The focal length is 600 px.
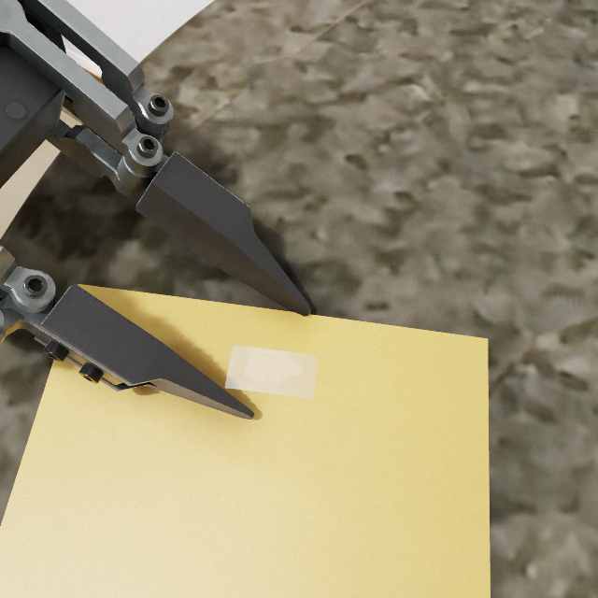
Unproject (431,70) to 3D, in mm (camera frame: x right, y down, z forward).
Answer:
(52, -90, 237)

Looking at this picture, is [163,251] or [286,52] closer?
[163,251]

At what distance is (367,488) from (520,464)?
45mm

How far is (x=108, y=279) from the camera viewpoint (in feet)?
0.630

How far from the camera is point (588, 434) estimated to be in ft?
0.578

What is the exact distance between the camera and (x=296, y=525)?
16.0 cm

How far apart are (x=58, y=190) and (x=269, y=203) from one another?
0.238ft

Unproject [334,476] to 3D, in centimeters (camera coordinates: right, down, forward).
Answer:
(1.0, 4.9, 16.6)

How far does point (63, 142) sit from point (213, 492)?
108 mm

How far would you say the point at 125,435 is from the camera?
169 millimetres

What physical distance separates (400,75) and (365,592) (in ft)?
0.603

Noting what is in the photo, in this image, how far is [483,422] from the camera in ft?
0.571

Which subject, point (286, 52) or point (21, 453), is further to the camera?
point (286, 52)

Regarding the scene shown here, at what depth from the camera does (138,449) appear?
0.167 m

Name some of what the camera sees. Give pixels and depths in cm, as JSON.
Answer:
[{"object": "tape", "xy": [291, 369], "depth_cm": 17.7}]

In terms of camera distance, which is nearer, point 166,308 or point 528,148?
point 166,308

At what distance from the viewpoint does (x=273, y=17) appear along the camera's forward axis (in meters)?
0.247

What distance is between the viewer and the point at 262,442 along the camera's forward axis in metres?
0.169
